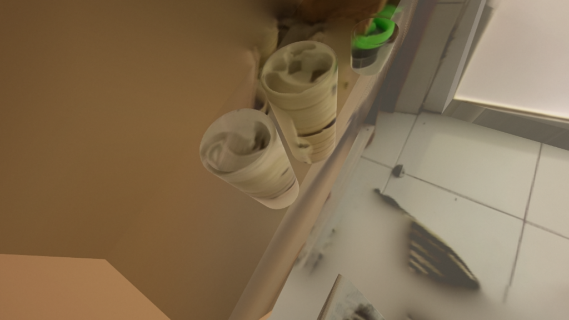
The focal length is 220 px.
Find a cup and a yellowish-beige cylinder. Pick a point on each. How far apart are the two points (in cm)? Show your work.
Cup: at (366, 50), depth ≈ 45.4 cm
Yellowish-beige cylinder: at (294, 98), depth ≈ 27.1 cm
Gap across the image ≈ 21.4 cm
Depth gap = 45.4 - 27.1 = 18.3 cm
Straight-line distance = √(gap across the image² + depth gap²) = √(21.4² + 18.3²) = 28.2 cm
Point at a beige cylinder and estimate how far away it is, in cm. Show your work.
Position in the image: (251, 145)
Edge pixels: (236, 188), (274, 125)
Apparent size = √((274 - 236)² + (188 - 125)²) = 74 px
Physical size ≈ 9.3 cm
Depth = focal length · physical size / apparent size = 220 · 9.3 / 74 = 27.6 cm
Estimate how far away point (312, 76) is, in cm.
30.8
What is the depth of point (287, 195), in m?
0.371
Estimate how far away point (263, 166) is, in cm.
25.9
